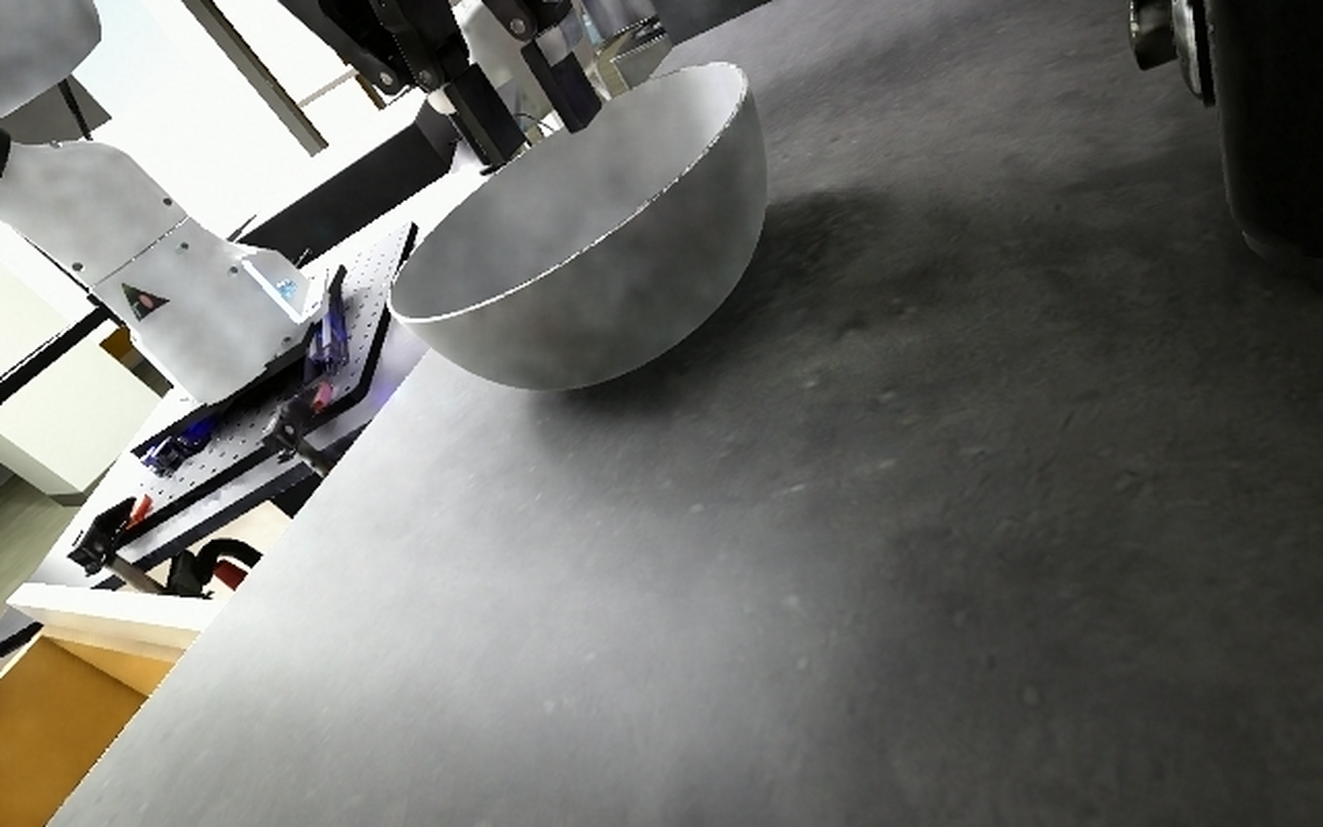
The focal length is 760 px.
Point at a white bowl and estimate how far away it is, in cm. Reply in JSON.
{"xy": [563, 220], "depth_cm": 39.3}
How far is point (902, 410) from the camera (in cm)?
21.8
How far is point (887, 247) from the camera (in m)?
0.282
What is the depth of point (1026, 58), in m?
0.334
